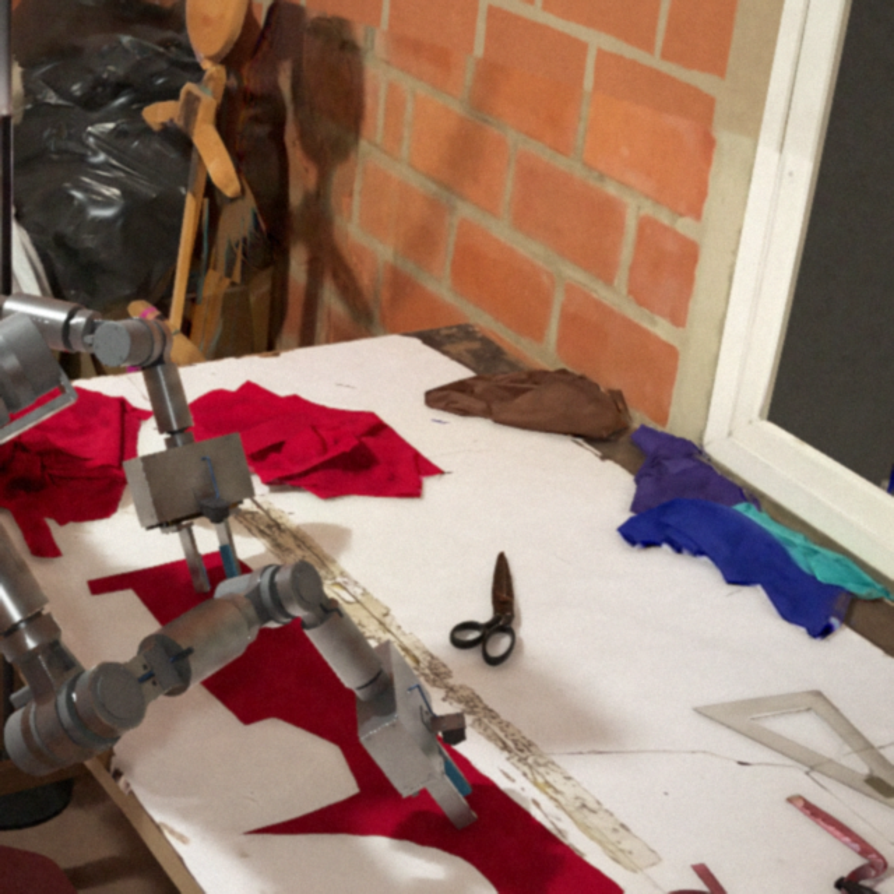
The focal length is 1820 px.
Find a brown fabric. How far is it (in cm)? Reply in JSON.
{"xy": [524, 397], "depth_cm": 279.0}
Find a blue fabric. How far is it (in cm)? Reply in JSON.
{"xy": [729, 537], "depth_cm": 241.5}
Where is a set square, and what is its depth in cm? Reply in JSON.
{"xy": [856, 768], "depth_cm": 200.1}
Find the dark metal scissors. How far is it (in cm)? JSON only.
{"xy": [502, 601], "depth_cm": 223.4}
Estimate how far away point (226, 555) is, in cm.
222.1
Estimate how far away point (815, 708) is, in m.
2.104
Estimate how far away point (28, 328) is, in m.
1.563
